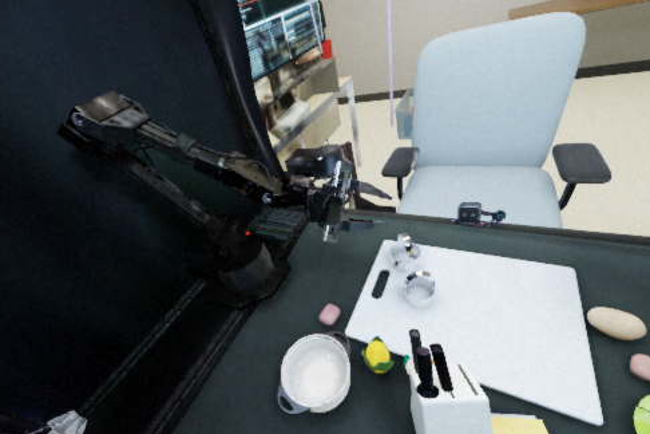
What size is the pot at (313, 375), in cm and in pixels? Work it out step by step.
Physical size ≈ 12.0 cm
Opposite edges: (280, 373), (350, 373)
Apparent size = 350 - 280 = 70 px
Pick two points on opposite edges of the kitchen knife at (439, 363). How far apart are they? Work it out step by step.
Physical size ≈ 5.8 cm
Opposite edges: (434, 342), (448, 393)
Apparent size = sqrt((448 - 434)^2 + (393 - 342)^2) = 53 px
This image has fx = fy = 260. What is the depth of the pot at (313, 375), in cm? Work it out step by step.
Distance from the camera = focal length * physical size / apparent size = 260 * 12.0 / 70 = 44.6 cm
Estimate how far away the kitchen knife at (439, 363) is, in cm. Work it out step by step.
Distance from the camera = focal length * physical size / apparent size = 260 * 5.8 / 53 = 28.5 cm
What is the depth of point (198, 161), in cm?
45.0
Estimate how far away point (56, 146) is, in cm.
45.0
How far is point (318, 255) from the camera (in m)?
0.70
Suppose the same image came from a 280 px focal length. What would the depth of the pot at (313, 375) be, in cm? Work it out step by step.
Distance from the camera = focal length * physical size / apparent size = 280 * 12.0 / 70 = 48.0 cm
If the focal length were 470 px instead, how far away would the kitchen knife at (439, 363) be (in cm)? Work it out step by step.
Distance from the camera = focal length * physical size / apparent size = 470 * 5.8 / 53 = 51.4 cm
